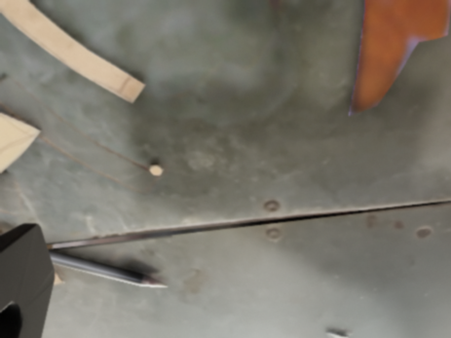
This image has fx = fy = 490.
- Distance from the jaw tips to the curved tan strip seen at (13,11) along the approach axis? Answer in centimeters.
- about 14.3cm
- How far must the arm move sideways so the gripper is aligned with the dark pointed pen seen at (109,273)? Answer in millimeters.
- 90mm to the left
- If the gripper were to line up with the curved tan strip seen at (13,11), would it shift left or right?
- left
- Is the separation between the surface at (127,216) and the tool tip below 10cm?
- no
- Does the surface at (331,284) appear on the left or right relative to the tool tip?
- right
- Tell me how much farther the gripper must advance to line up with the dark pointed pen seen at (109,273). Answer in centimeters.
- about 14.1cm
